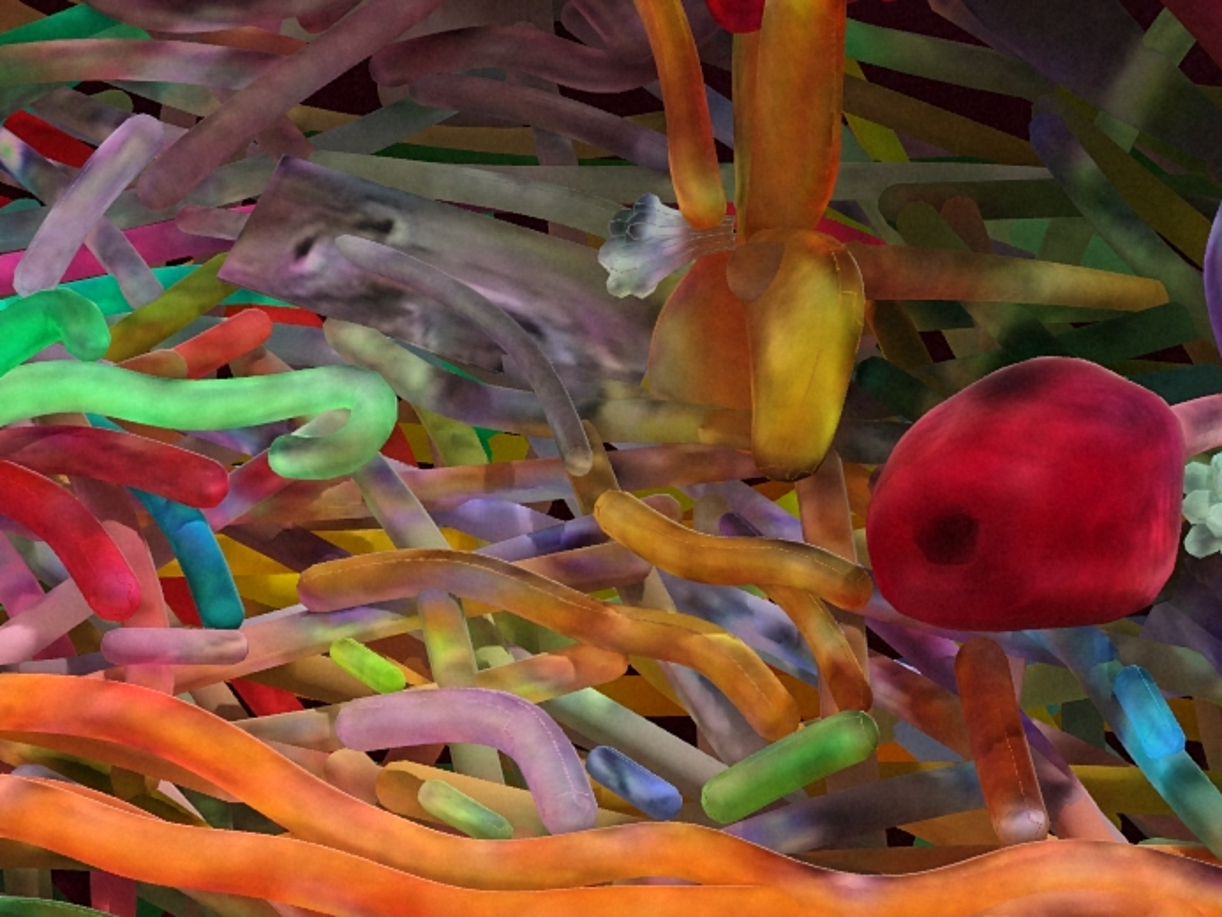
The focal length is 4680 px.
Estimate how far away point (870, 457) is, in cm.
59.7
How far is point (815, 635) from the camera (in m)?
0.55
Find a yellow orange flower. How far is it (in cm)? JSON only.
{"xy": [774, 342], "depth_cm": 56.5}
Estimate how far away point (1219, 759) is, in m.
0.60
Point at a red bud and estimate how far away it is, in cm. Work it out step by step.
Location: (1058, 529)
Endpoints: (1025, 629), (1085, 359)
Apparent size = √((1085 − 1025)² + (629 − 359)²) = 277 px
True size ≈ 3.2 cm
Distance = focal length × true size ÷ apparent size = 4680 × 3.2 ÷ 277 = 54.1 cm
